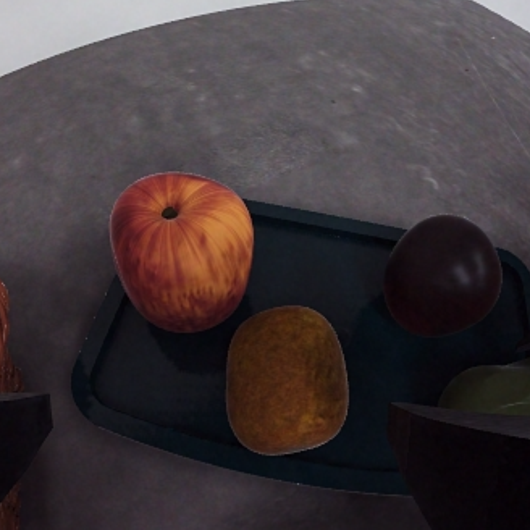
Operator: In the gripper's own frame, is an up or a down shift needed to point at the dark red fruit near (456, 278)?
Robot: up
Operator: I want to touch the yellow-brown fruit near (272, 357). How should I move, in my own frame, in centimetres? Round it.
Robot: 2 centimetres to the right, then 1 centimetre up, then 7 centimetres forward
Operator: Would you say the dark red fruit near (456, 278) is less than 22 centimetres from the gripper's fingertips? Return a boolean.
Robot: true
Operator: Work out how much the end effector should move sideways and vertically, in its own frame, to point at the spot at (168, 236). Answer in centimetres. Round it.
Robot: 3 centimetres to the left, then 5 centimetres up
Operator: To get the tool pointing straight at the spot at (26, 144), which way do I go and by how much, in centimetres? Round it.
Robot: 21 centimetres to the left, then 15 centimetres up
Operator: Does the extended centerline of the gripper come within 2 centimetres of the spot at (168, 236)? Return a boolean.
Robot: false
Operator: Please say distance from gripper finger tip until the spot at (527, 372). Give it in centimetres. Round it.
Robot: 14 centimetres
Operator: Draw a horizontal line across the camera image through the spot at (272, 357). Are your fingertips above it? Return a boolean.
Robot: false
